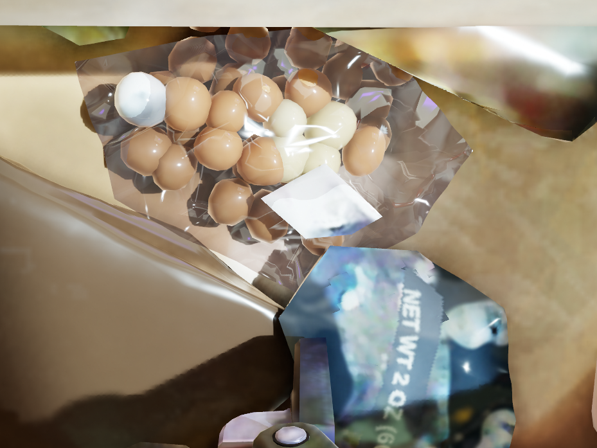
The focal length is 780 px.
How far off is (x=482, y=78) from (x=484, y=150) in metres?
0.048

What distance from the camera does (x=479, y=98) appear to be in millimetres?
153

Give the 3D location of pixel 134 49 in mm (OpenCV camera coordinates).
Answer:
(-36, -38, 171)

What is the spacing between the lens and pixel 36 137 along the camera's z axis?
169 mm

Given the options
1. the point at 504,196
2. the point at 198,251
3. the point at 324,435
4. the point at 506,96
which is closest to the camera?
the point at 324,435

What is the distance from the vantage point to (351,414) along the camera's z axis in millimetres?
162

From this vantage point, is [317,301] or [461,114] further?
[461,114]

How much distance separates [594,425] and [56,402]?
0.113 m

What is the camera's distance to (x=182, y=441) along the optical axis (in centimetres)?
17.0

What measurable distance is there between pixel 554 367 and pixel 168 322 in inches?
4.22

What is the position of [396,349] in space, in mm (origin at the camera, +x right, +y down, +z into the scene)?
(20, 26, 161)

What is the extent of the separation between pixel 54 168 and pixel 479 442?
0.108m

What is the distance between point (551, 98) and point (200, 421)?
9.9cm

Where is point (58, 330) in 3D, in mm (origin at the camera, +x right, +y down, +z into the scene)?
(-49, 22, 161)

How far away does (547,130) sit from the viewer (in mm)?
157

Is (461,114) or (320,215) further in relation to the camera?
(461,114)

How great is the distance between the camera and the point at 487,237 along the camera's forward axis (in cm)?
19.9

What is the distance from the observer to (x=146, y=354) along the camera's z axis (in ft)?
0.543

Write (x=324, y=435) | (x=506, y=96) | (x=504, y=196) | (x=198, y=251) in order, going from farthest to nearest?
1. (x=504, y=196)
2. (x=198, y=251)
3. (x=506, y=96)
4. (x=324, y=435)

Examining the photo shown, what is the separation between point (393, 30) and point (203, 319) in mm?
71

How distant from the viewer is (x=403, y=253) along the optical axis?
0.170 metres

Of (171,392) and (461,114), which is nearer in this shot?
(171,392)

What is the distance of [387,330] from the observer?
0.530 feet
